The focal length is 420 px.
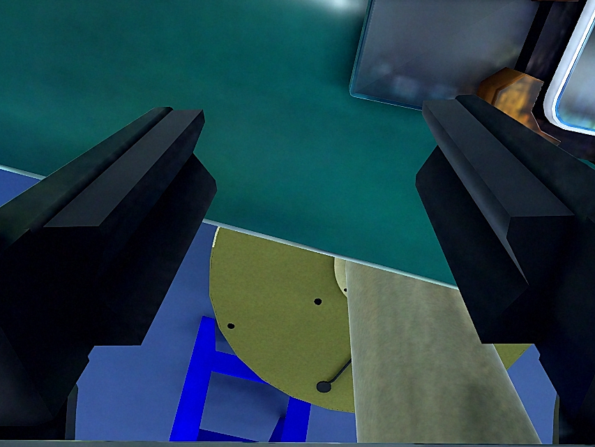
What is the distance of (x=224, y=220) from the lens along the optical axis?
0.190 metres

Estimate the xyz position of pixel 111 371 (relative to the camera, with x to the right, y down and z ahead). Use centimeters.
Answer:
(-57.1, 45.5, 130.1)

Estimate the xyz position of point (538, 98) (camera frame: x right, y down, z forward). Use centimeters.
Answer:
(7.9, -4.1, 13.6)

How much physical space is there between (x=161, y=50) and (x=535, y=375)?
4.534ft

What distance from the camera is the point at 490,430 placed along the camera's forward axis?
307 millimetres

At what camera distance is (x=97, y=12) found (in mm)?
154

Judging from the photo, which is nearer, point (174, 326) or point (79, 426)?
point (174, 326)

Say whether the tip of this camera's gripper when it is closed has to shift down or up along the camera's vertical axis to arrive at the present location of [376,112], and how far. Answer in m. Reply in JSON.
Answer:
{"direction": "up", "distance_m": 0.023}

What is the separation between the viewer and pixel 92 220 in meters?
0.056

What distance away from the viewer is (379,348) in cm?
41.5

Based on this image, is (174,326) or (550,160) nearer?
(550,160)

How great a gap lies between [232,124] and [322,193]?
0.154ft

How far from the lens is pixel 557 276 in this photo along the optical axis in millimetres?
54

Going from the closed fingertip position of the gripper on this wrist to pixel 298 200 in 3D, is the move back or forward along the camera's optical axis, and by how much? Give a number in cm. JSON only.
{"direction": "forward", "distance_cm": 7.7}

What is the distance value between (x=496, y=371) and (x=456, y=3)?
1.111ft

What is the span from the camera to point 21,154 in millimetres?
182

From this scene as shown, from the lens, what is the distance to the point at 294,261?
66.3 centimetres

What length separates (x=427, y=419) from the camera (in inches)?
12.70

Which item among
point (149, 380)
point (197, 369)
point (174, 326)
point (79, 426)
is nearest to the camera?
point (197, 369)

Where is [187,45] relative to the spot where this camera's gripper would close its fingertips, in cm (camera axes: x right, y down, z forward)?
(-4.5, -4.6, 5.1)

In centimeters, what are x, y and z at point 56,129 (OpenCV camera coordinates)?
(-9.9, -3.9, 17.6)

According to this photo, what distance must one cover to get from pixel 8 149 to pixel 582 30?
215 mm

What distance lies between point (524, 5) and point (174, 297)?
113.4cm

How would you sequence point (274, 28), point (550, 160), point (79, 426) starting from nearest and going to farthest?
point (550, 160) → point (274, 28) → point (79, 426)

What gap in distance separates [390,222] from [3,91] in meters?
0.167

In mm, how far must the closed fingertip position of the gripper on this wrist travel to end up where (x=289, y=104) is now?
64

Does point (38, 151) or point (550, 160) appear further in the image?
point (38, 151)
